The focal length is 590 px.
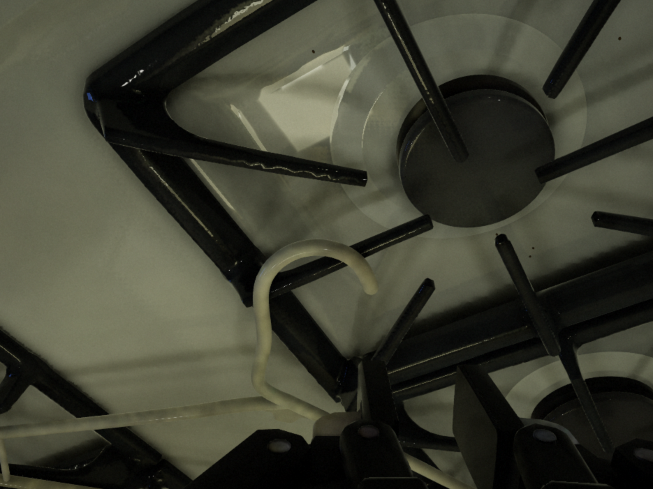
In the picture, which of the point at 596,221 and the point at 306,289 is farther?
the point at 306,289

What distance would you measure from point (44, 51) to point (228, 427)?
25.6 cm

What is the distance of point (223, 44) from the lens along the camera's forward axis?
22.9 centimetres

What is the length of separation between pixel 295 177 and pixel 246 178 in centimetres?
2.4

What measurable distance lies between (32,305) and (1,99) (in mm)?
123

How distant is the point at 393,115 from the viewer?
0.264 meters

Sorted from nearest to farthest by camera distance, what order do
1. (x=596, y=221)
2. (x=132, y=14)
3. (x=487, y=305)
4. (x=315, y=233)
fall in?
(x=132, y=14) < (x=596, y=221) < (x=315, y=233) < (x=487, y=305)

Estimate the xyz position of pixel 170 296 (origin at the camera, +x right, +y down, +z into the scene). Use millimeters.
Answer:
(-84, 28, 318)

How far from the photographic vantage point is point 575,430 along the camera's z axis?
378mm

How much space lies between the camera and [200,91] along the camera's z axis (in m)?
0.257

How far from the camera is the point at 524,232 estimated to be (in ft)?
1.006

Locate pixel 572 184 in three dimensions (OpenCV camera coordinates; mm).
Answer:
(119, -29, 288)

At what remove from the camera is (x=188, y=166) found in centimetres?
26.8

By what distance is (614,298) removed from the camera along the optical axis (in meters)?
0.303

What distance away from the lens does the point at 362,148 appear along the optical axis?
0.275 metres

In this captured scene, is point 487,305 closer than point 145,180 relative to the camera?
No

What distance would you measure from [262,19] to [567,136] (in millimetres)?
147

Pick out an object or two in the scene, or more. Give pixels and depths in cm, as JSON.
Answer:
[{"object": "white coat hanger", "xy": [288, 404], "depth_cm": 31.2}, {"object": "burner grate", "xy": [172, 48], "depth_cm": 22.7}]
